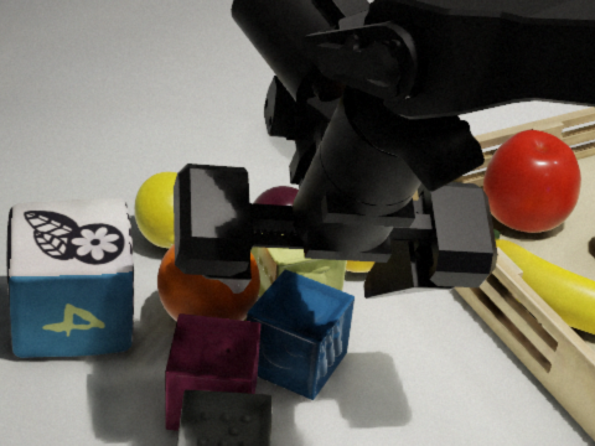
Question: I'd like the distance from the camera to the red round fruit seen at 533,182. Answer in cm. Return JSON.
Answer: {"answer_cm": 88.0}

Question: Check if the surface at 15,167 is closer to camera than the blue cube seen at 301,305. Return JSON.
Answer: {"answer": false}

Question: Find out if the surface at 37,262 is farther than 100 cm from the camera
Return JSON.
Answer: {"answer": false}

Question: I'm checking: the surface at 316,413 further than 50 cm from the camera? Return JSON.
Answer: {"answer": true}

